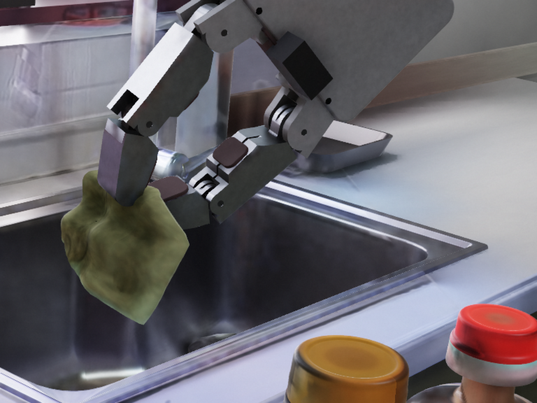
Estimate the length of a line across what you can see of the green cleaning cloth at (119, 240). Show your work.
Actual span ≈ 8.6 cm
Opposite edges: (91, 295), (149, 186)
Apparent span = √((149 − 91)² + (295 − 186)²) = 123 px
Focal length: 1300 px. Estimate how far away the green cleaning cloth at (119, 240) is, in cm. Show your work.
Depth = focal length × actual span / apparent span = 1300 × 8.6 / 123 = 90.9 cm
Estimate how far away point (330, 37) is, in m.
0.925
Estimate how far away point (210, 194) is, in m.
0.934
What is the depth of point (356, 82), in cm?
95.2
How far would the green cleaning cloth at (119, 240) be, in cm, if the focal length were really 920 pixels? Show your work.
Depth = focal length × actual span / apparent span = 920 × 8.6 / 123 = 64.3 cm
